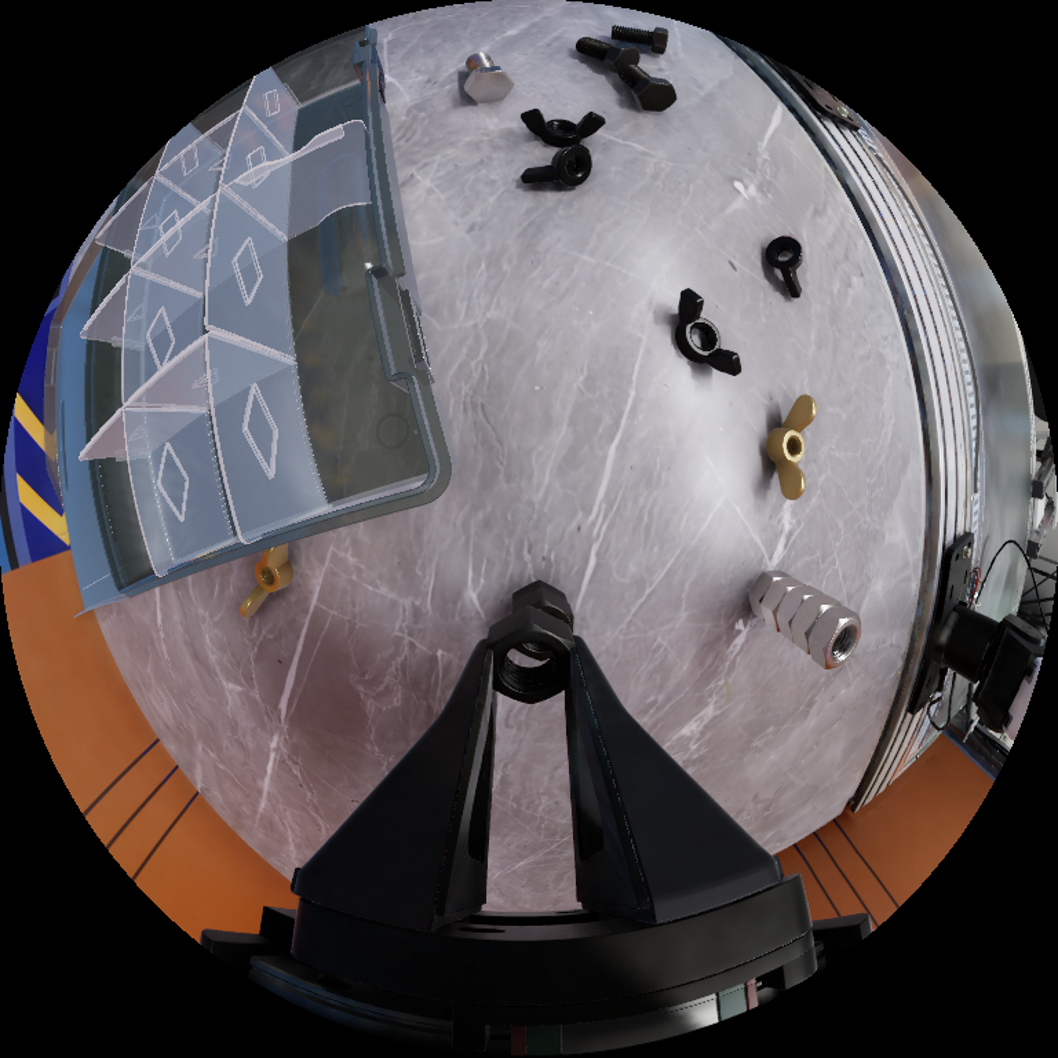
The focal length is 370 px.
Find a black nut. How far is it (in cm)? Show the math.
Pixel: (518, 621)
Endpoints: (485, 647), (570, 661)
Size in pixels = sqrt((570 - 485)^2 + (661 - 647)^2) = 86 px
Real size ≈ 2.3 cm
Depth = focal length * real size / size in pixels = 370 * 2.3 / 86 = 9.9 cm
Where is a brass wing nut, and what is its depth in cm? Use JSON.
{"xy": [276, 566], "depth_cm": 13.8}
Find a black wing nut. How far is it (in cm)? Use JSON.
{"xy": [529, 116], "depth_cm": 9.2}
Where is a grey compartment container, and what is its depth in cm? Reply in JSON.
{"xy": [291, 250], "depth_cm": 11.5}
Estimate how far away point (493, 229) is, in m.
0.12
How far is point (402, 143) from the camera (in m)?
0.11
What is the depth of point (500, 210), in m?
0.12
